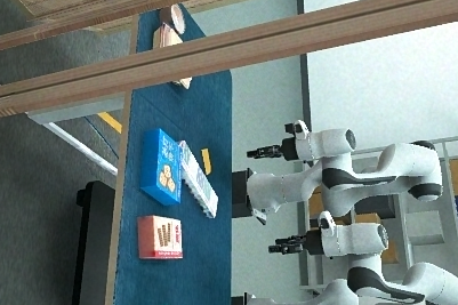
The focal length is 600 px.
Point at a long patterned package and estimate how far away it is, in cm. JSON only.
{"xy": [207, 197], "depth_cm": 193.3}
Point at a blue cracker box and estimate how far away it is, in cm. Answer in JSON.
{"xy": [169, 176], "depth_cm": 167.1}
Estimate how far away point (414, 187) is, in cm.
212.6
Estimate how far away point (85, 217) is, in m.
2.36
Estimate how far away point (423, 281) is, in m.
1.82
